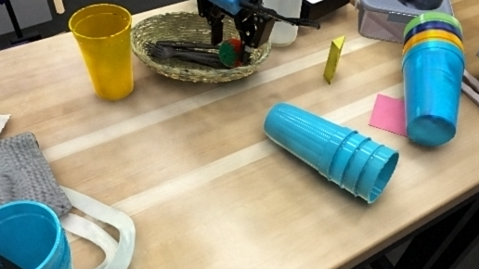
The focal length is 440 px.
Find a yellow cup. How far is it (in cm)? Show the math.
Pixel: (98, 30)
Endpoints: (99, 4), (101, 98)
Size in pixels = √((101 − 99)² + (98 − 4)²) = 94 px
Actual size ≈ 14.0 cm
Distance = focal length × actual size / size in pixels = 440 × 14.0 / 94 = 65.5 cm
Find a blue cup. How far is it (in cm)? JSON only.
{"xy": [423, 108], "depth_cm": 61.2}
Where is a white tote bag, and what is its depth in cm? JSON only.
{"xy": [115, 252], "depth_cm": 48.0}
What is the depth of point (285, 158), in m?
0.627
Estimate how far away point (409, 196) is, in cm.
59.0
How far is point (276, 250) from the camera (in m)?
0.529
